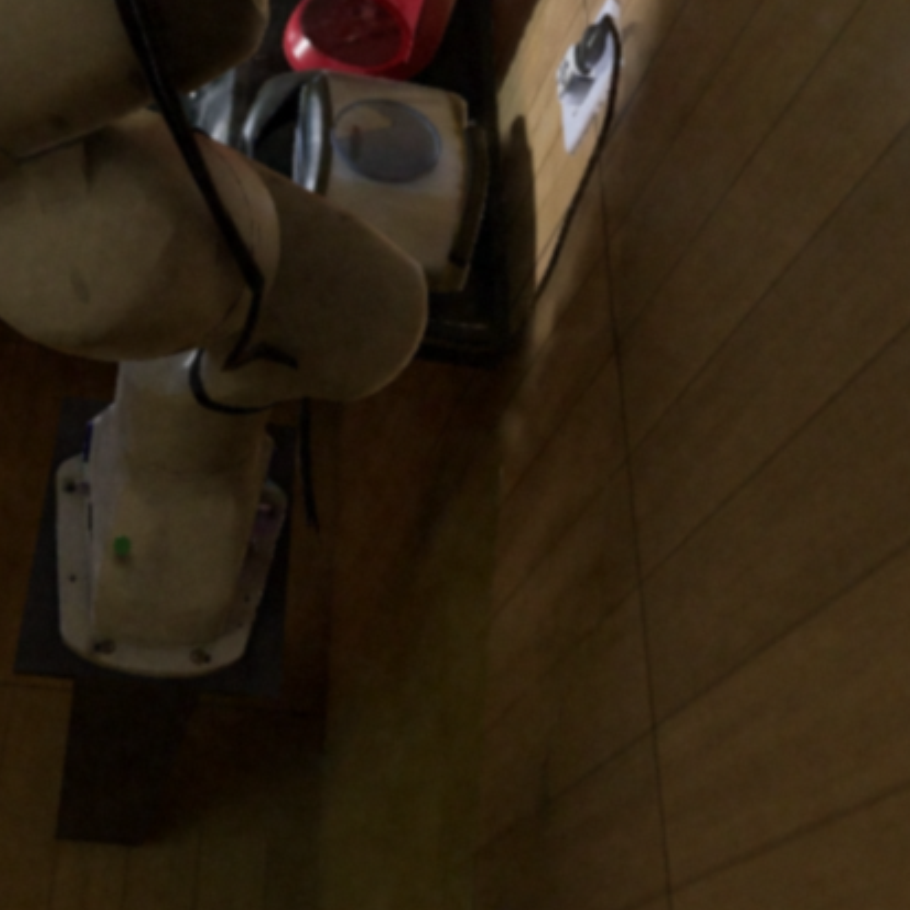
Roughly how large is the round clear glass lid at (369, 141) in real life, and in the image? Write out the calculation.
True size ≈ 10.7 cm
Endpoints: (330, 141), (440, 141)
Size in pixels = 440 - 330 = 110 px
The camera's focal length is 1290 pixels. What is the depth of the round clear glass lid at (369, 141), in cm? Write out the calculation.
Distance from the camera = focal length × true size / size in pixels = 1290 × 10.7 / 110 = 125.5 cm
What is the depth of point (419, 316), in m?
0.748
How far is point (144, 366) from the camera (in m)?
0.844
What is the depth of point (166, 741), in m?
1.292
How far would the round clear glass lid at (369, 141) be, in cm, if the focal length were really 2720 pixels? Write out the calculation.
Distance from the camera = focal length × true size / size in pixels = 2720 × 10.7 / 110 = 264.6 cm
